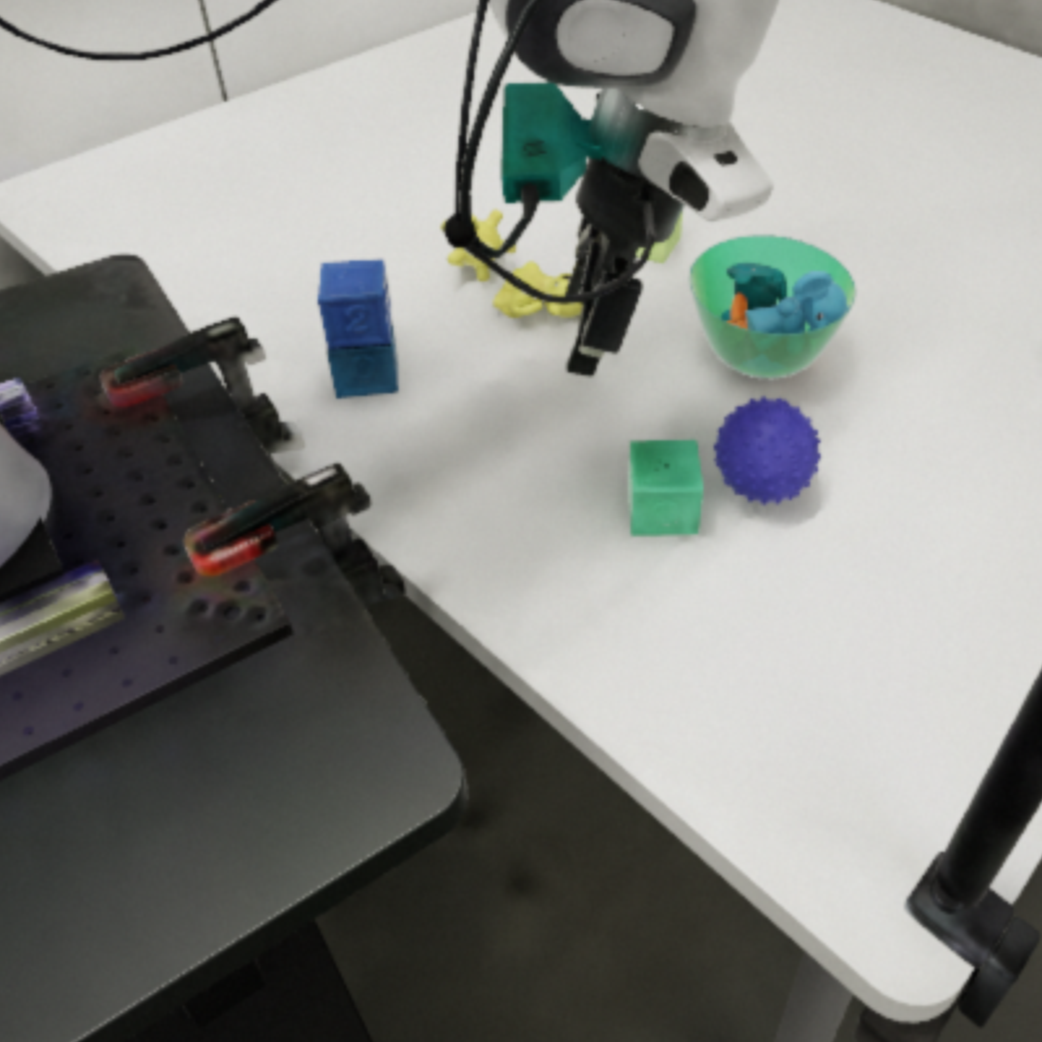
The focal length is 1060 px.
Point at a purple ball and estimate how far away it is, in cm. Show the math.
Pixel: (767, 438)
Edges: (747, 403), (789, 499)
Size in the image = √((789 - 747)² + (499 - 403)²) = 105 px
Real size ≈ 8.2 cm
Distance from the camera = focal length · real size / size in the image = 1060 · 8.2 / 105 = 82.8 cm
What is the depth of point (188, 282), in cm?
105.9
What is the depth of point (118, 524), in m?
0.68
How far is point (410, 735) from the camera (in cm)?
58.6
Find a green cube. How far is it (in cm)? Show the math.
Pixel: (655, 467)
Edges: (665, 440), (665, 535)
Size in the image = 535 - 440 = 95 px
Real size ≈ 7.4 cm
Distance from the camera = focal length · real size / size in the image = 1060 · 7.4 / 95 = 82.6 cm
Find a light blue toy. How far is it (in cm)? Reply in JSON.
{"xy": [795, 311], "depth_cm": 90.0}
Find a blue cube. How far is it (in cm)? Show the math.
Pixel: (360, 290)
Edges: (351, 260), (356, 345)
Size in the image = √((356 - 351)² + (345 - 260)²) = 85 px
Real size ≈ 7.3 cm
Distance from the camera = focal length · real size / size in the image = 1060 · 7.3 / 85 = 91.0 cm
